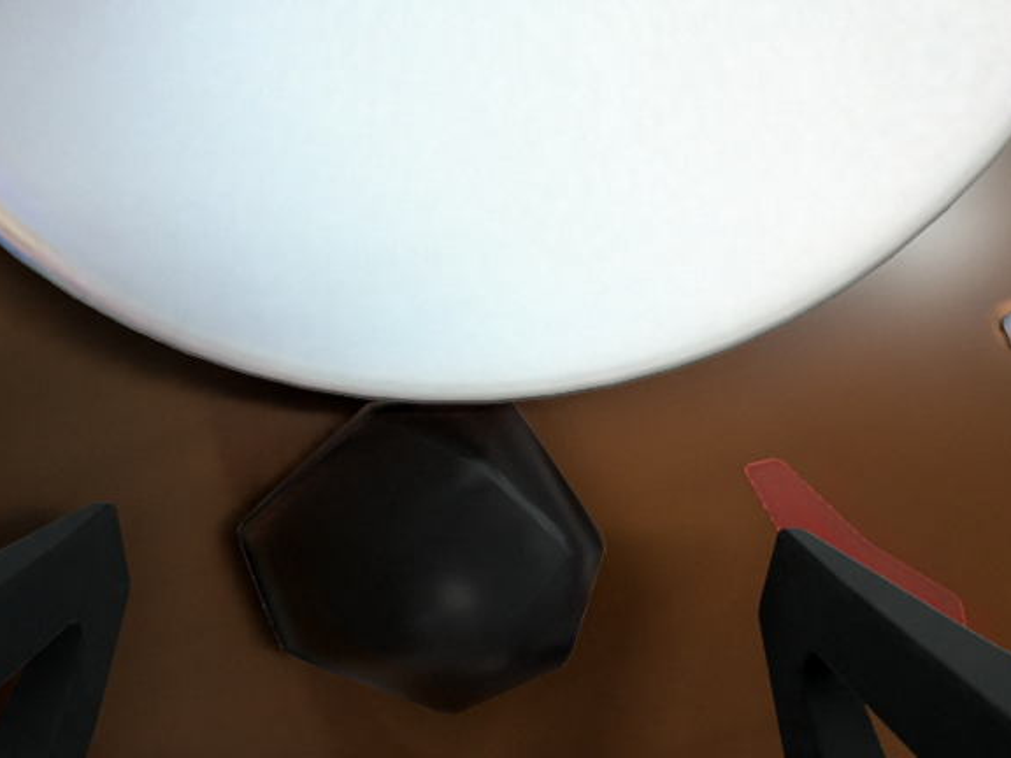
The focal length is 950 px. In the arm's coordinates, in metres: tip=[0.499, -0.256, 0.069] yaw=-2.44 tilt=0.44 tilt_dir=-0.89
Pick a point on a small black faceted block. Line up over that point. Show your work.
Small black faceted block: pixel (409, 590)
Spot straight below the gripper: (441, 532)
Gap right in the picture ≈ -0.004 m
Gap up in the picture ≈ -0.008 m
Picture right, in the arm's axes = (cos(yaw), sin(yaw)) = (cos(-2.44), sin(-2.44)) = (-0.764, -0.645)
Picture up, in the arm's axes = (-sin(yaw), cos(yaw)) = (0.645, -0.764)
Move = gap right × picture right + gap up × picture up = -0.004 × (-0.764, -0.645) + (-0.008) × (0.645, -0.764) = (-0.002, 0.009) m
Target = tip + move = (0.499, -0.256) + (-0.002, 0.009) = (0.497, -0.247) m
Length of the move = √((-0.002)² + 0.009²) = 0.009 m
Lined up before moving (within 0.02 m)? 0.009 < 0.02, so yes
